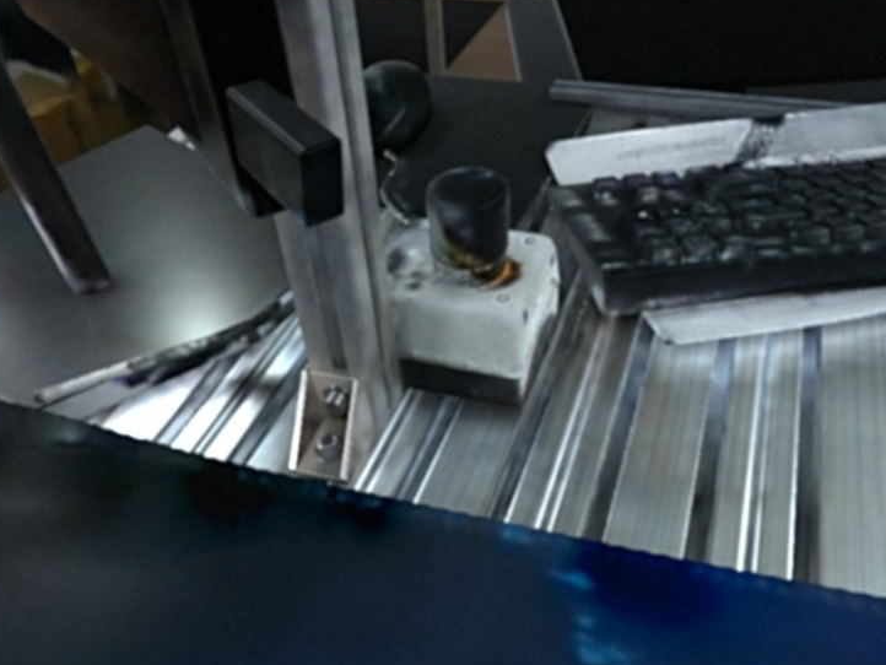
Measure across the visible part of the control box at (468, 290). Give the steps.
Actual span: about 10.2 cm
Endpoints: (449, 396), (491, 170)
Span in pixels = sqrt((491 - 449)^2 + (396 - 170)^2) = 230 px
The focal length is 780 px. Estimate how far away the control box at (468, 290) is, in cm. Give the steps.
Distance from the camera = focal length * actual span / span in pixels = 780 * 10.2 / 230 = 34.6 cm
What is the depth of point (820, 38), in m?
1.049
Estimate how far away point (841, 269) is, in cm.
40.3
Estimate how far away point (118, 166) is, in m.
0.523
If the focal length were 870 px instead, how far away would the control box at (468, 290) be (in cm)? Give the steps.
Distance from the camera = focal length * actual span / span in pixels = 870 * 10.2 / 230 = 38.6 cm
